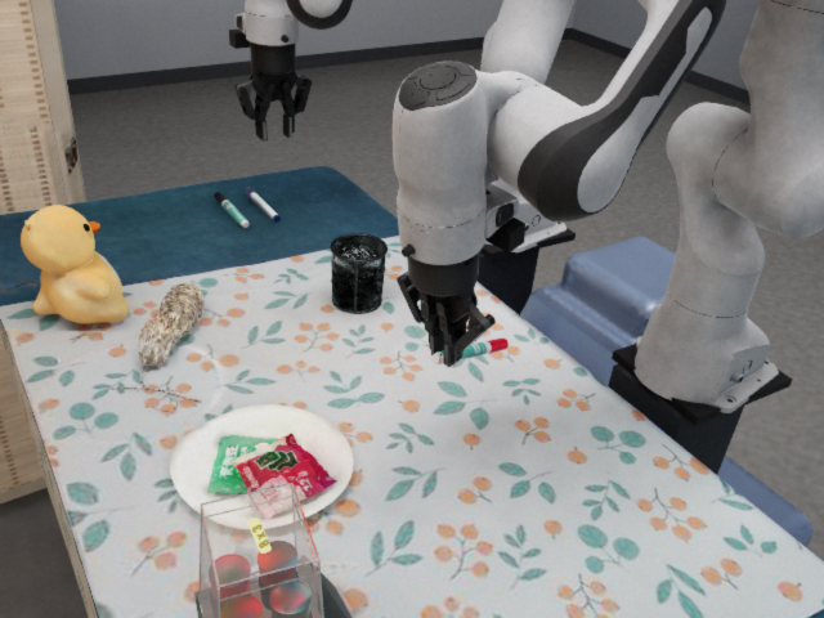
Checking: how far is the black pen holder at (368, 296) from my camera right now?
48.8in from the camera.

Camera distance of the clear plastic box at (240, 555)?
Somewhere near 24.3in.

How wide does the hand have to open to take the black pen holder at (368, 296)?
I'd say 3.2in.

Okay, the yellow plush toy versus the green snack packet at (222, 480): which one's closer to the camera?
The green snack packet, it seems.

